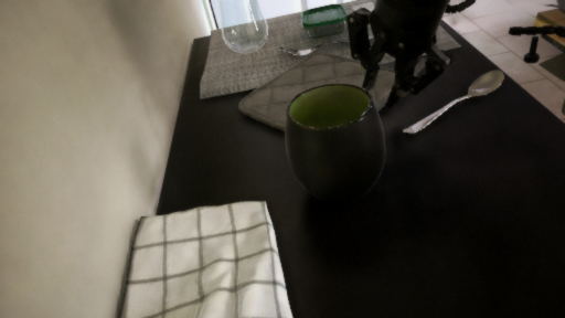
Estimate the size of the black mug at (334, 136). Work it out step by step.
Physical span ≈ 12.9 cm
Opposite edges: (334, 83), (334, 204)
Span in pixels = 204 - 83 = 121 px
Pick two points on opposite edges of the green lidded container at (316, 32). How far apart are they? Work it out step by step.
Physical span ≈ 6.8 cm
Opposite edges: (309, 32), (344, 28)
Span in pixels = sqrt((344 - 309)^2 + (32 - 28)^2) = 35 px
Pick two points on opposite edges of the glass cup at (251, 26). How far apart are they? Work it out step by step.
Physical span ≈ 8.7 cm
Opposite edges: (222, 26), (268, 26)
Span in pixels = 268 - 222 = 46 px
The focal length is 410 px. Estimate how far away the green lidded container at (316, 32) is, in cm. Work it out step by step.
Distance from the camera = focal length * physical span / span in pixels = 410 * 6.8 / 35 = 79.7 cm
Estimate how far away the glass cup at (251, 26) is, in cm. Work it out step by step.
Distance from the camera = focal length * physical span / span in pixels = 410 * 8.7 / 46 = 77.5 cm
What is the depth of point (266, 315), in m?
0.343
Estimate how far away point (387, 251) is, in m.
0.397
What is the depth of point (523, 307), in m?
0.331
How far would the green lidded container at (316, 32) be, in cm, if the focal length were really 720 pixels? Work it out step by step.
Distance from the camera = focal length * physical span / span in pixels = 720 * 6.8 / 35 = 139.9 cm
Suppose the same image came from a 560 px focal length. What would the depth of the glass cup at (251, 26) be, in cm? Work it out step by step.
Distance from the camera = focal length * physical span / span in pixels = 560 * 8.7 / 46 = 105.9 cm
